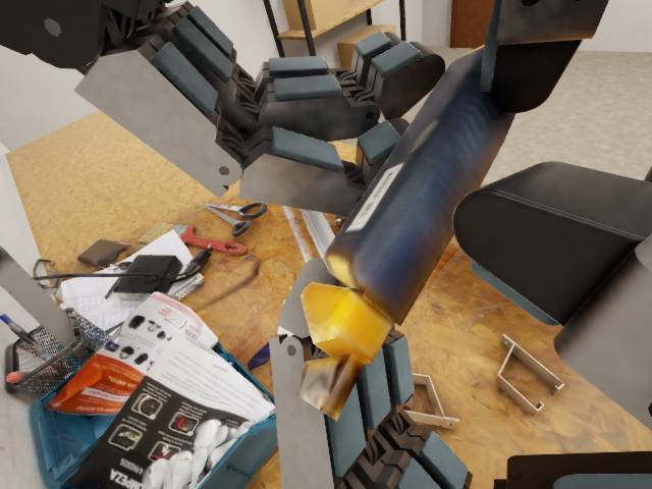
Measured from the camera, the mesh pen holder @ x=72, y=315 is 38 centimeters away.
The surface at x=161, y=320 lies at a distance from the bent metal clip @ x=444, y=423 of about 33 centimeters.
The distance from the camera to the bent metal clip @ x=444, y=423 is 30 centimeters.
